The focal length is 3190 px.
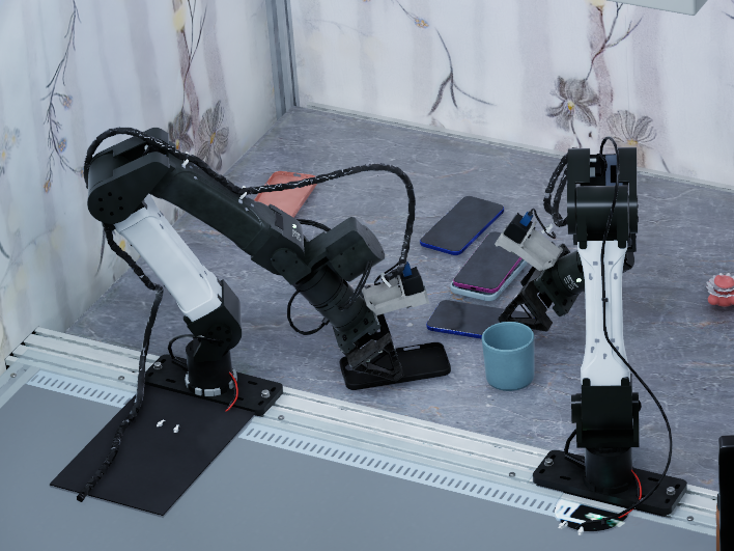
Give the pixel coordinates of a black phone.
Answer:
(448, 241)

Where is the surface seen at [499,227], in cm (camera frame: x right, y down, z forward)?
(19.9, -7.2, 480.3)

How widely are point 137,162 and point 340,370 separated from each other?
47.2cm

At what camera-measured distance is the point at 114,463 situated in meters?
4.353

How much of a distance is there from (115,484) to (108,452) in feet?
0.243

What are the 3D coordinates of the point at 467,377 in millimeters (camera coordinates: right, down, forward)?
(141, 143, 4480)

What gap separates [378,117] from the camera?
5129mm

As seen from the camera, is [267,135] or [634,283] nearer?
[634,283]

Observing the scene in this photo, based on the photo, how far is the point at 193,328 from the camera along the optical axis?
4400mm

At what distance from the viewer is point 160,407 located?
445.7cm

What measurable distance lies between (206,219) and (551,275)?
506 mm

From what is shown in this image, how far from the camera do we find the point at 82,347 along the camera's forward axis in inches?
181.41

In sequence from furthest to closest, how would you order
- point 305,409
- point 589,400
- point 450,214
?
1. point 450,214
2. point 305,409
3. point 589,400

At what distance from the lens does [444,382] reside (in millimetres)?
4473

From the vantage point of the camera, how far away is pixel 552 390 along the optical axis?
4.438m

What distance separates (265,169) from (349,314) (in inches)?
25.05

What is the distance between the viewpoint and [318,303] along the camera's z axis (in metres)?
4.398

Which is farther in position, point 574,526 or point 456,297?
point 456,297

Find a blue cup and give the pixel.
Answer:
(514,342)
